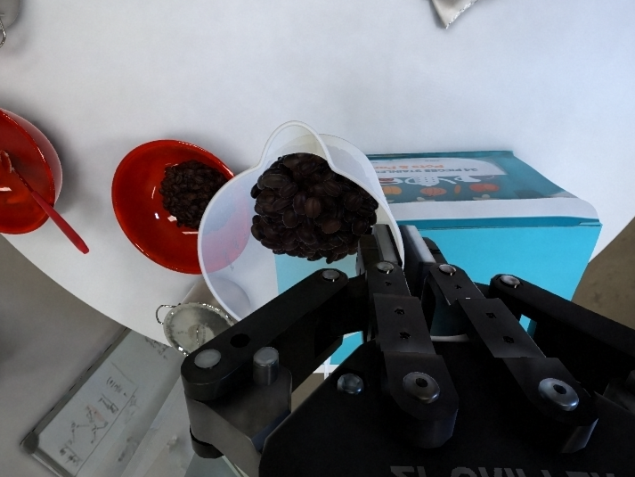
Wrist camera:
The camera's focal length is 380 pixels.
Judging from the image, how far is the steel pot near [1, 3] from the red bowl near [146, 175], in cm? Number only. 20.9
60 centimetres: is the steel pot near [1, 3] farther than that from the camera? no
Give me the range from the camera to the red bowl near [146, 175]. (in cm) Number only. 45.3
